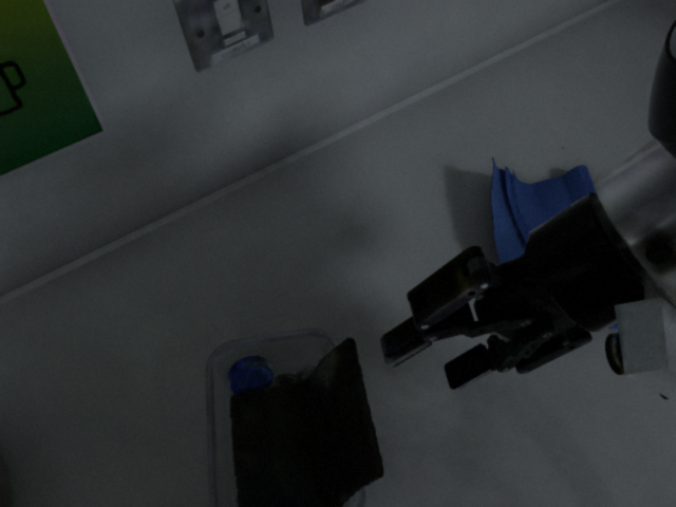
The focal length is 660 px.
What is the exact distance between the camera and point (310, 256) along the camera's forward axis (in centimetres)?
69.4

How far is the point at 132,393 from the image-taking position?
609 millimetres

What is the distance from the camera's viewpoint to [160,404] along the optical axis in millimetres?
601

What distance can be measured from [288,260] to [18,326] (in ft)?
0.92

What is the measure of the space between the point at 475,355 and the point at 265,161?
383 mm

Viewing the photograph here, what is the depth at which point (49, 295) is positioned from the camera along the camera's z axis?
26.97 inches

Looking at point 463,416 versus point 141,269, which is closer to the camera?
point 463,416

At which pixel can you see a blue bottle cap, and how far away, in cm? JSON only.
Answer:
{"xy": [243, 378], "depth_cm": 57.6}

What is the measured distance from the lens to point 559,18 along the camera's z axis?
897 millimetres

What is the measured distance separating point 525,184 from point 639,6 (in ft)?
1.32

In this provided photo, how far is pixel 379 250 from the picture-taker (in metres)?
0.69

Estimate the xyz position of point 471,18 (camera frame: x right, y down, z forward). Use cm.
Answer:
(16.2, -28.5, 79.9)

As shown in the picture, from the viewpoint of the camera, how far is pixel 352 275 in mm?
676

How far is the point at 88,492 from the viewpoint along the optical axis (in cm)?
55.5

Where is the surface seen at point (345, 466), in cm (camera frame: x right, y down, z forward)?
(0.6, 16.1, 49.7)

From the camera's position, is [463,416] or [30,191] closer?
[463,416]

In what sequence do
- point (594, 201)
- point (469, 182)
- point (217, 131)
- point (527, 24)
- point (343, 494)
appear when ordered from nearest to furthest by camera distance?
point (594, 201) < point (343, 494) < point (217, 131) < point (469, 182) < point (527, 24)

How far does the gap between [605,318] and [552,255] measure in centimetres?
4.8
